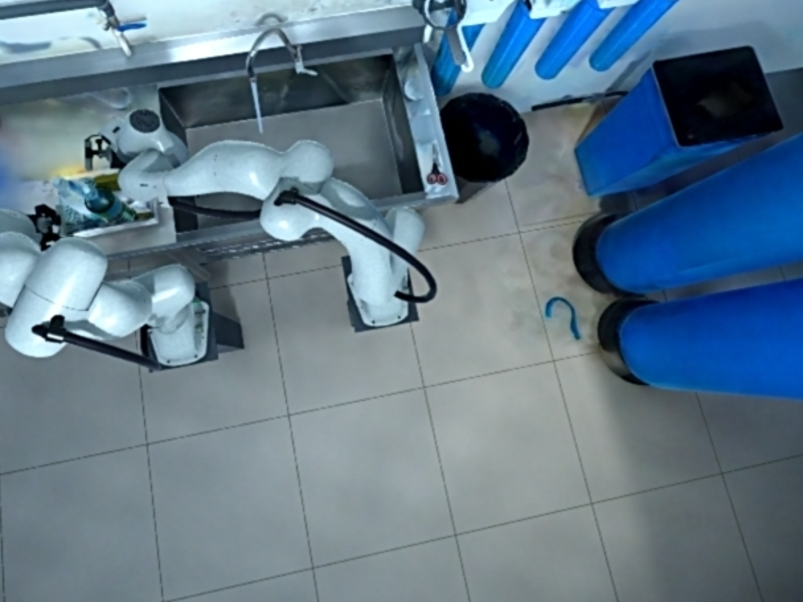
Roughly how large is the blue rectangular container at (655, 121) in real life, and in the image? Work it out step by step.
Real span: about 85.4 cm
Edges: (575, 155), (765, 75)
Apparent span = sqrt((765 - 575)^2 + (155 - 75)^2) = 206 px
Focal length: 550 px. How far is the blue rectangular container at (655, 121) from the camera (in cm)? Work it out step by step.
Distance from the camera = focal length * real span / apparent span = 550 * 85.4 / 206 = 228.0 cm
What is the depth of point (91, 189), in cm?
148.2
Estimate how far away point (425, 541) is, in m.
2.375
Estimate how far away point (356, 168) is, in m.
2.176
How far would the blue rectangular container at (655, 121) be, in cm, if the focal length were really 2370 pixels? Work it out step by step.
Distance from the camera = focal length * real span / apparent span = 2370 * 85.4 / 206 = 982.5 cm
